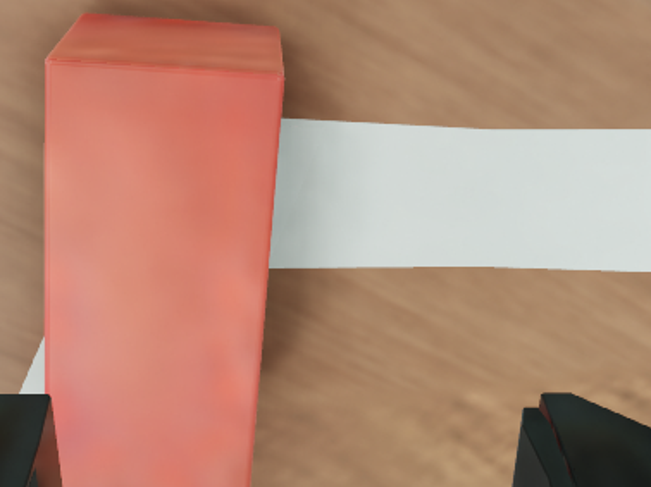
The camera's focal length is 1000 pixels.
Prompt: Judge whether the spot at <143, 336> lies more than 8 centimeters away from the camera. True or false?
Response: true

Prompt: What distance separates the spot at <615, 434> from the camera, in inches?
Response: 3.3 inches

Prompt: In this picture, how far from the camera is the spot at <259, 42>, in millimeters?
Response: 128 millimeters

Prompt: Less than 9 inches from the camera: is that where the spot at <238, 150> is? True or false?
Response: true

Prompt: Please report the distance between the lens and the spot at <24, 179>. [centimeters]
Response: 14.6 centimeters

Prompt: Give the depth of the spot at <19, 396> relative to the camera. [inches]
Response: 3.4 inches

